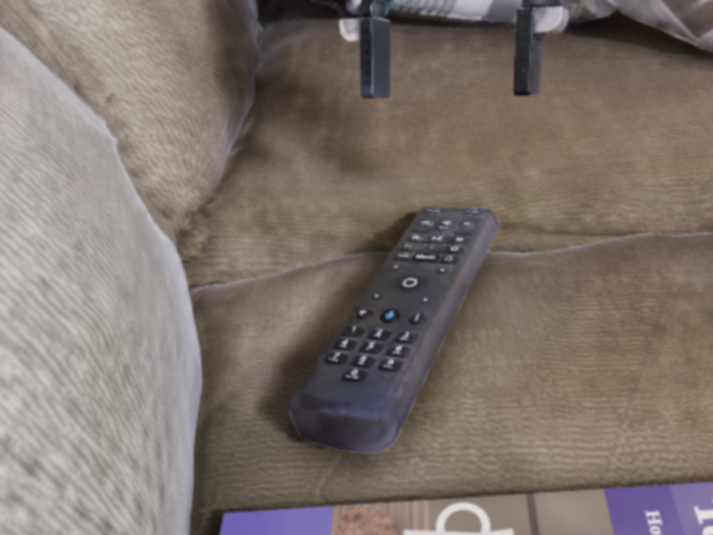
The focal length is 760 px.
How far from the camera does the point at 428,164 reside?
49.1cm

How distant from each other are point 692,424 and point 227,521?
7.60 inches

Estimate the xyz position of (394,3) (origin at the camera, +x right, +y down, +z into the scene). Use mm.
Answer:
(31, -216, 617)

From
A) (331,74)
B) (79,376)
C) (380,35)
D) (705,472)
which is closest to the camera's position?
(79,376)

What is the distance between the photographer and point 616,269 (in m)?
0.398

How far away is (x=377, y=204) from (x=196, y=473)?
198 millimetres

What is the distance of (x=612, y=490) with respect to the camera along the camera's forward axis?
280 millimetres

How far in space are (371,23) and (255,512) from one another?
22.5 cm

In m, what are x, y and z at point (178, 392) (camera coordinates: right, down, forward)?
(-0.072, 0.050, 0.306)

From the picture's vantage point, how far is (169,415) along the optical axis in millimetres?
281

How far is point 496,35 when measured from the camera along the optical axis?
61.1cm

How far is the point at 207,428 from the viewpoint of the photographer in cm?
34.9

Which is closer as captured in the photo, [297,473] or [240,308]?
[297,473]

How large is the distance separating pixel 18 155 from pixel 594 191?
12.76 inches

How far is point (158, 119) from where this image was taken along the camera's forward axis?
0.432m

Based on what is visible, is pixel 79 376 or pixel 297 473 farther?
pixel 297 473

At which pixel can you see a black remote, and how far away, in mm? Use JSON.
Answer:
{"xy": [362, 403], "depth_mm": 310}

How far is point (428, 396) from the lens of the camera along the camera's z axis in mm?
344
